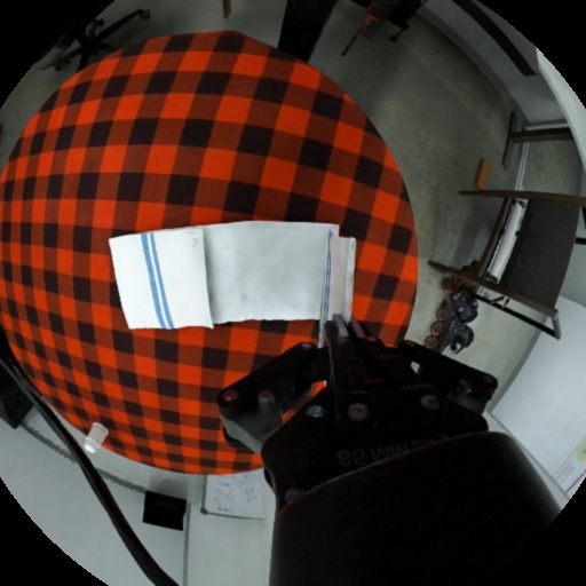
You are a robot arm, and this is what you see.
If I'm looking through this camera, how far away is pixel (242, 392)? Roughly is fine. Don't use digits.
eight centimetres
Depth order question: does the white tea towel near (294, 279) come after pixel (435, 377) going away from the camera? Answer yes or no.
yes
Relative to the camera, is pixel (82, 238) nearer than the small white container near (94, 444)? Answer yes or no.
yes
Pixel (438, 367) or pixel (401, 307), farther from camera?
pixel (401, 307)
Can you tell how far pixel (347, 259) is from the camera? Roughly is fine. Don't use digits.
fourteen centimetres
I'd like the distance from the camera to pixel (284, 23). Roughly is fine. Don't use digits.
twenty-four centimetres
